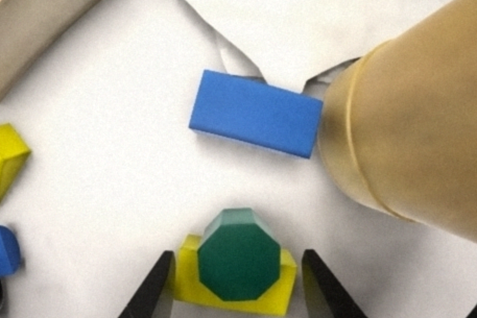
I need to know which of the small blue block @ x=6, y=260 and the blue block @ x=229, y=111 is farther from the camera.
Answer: The small blue block is the farther one.
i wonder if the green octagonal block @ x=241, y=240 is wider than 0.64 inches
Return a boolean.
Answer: True
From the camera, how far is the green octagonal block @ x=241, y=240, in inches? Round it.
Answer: I'd estimate 5 inches.
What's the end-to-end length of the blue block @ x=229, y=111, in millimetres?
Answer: close to 60 millimetres
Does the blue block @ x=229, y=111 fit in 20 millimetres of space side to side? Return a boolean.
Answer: False
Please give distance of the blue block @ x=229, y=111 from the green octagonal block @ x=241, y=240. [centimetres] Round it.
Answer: 6 centimetres
